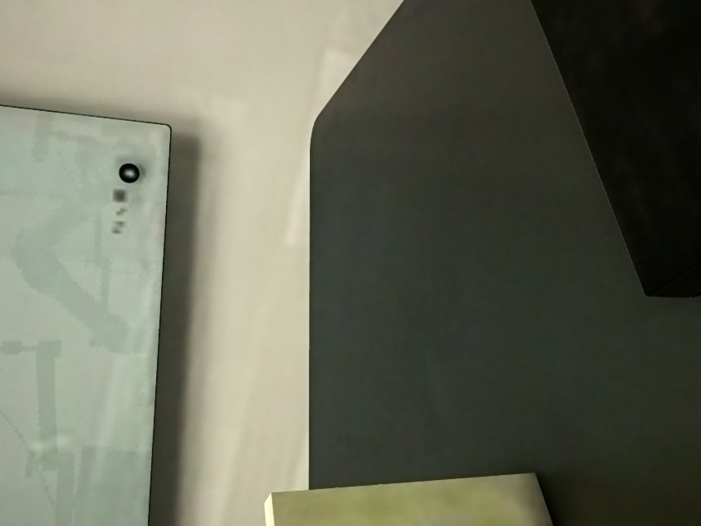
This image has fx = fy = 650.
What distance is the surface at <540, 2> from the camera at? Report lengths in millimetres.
148
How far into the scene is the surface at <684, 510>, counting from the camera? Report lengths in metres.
0.137
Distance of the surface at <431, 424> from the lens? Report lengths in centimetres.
25.3
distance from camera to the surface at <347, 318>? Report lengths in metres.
0.355
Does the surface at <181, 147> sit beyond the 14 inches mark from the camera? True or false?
true
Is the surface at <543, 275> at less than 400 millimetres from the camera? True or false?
true
